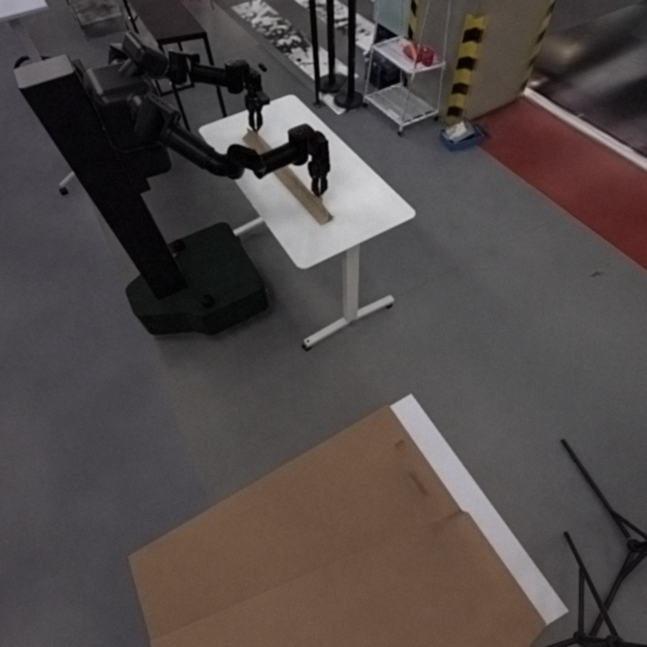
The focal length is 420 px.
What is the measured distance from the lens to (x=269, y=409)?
7.299ft

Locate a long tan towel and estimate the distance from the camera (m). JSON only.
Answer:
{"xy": [297, 189], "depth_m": 1.954}

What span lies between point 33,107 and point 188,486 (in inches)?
65.21

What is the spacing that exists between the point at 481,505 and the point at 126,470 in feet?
5.609

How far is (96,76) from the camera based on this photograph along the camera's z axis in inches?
58.02

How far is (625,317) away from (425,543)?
68.84 inches

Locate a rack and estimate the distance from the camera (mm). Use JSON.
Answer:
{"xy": [406, 104], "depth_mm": 3287}

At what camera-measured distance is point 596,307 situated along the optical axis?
248.4 centimetres

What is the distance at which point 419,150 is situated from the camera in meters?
3.383

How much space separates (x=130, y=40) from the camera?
4.672ft

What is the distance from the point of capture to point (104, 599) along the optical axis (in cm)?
178.9

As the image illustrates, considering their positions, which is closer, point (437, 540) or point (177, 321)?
point (437, 540)

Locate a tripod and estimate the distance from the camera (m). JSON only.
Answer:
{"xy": [592, 641], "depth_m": 1.464}

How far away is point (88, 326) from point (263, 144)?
1539 millimetres

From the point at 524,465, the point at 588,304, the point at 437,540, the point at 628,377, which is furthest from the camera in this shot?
the point at 588,304

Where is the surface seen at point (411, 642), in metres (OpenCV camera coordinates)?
(0.347, 1.257, 1.656)

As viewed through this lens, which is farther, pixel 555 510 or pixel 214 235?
pixel 214 235

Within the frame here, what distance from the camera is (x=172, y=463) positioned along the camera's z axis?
209.2cm

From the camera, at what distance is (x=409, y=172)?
10.625 ft

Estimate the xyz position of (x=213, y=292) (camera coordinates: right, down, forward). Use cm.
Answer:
(-59.3, -16.6, 226.7)
